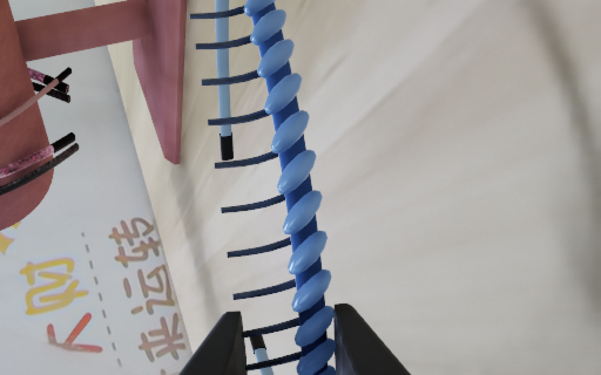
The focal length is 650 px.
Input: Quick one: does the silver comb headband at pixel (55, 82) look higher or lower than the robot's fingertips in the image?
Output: Higher.
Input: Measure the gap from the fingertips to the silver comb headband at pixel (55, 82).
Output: 0.355 m.
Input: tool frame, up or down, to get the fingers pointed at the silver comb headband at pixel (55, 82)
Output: Down.
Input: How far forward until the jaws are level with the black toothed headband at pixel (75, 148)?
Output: 0.348 m.
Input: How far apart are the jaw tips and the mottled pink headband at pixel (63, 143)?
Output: 0.383 m.
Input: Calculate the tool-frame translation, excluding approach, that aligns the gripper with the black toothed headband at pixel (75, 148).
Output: Left 0.149 m, then down 0.129 m.
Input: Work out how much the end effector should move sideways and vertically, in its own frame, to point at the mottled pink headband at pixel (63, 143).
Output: Left 0.151 m, then down 0.117 m.
